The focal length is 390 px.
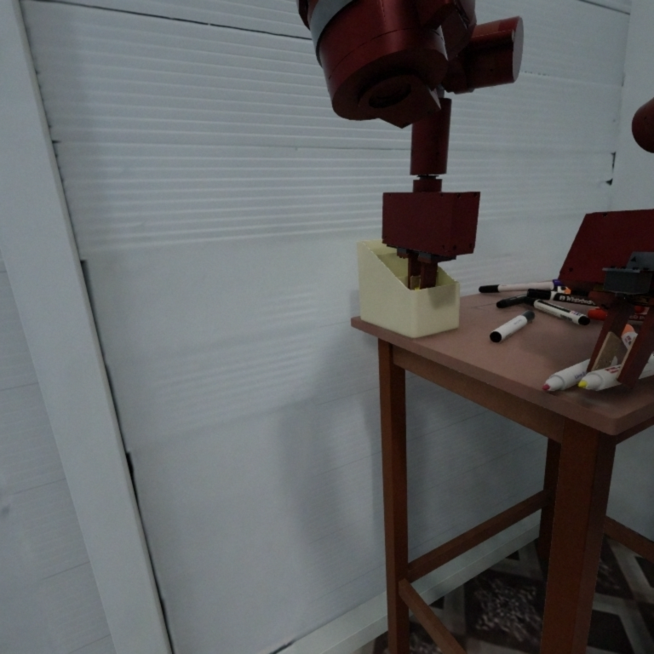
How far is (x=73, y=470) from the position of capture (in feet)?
1.725

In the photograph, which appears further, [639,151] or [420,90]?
[639,151]

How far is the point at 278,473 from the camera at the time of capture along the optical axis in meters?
0.738

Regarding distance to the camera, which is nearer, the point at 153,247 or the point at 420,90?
the point at 420,90

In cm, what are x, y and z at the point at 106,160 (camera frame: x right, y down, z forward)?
(-29.4, -22.2, 51.4)

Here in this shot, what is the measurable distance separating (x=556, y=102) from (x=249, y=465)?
1019 millimetres

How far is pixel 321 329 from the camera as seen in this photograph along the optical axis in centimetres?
71.6

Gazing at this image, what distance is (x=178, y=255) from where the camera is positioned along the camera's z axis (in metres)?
0.579

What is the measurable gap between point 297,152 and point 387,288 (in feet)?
0.889

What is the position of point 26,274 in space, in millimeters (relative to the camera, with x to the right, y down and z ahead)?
(-356, -62, 458)

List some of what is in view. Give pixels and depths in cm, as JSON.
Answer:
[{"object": "marker", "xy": [601, 378], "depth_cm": 32.1}]

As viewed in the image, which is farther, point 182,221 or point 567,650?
point 182,221

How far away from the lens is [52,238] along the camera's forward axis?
46.2 cm

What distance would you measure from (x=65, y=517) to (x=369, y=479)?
21.90 inches

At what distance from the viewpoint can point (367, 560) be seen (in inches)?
35.35

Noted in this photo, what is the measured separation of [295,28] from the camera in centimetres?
58.8

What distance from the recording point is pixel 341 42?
0.629 feet

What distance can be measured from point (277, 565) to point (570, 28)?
130.2cm
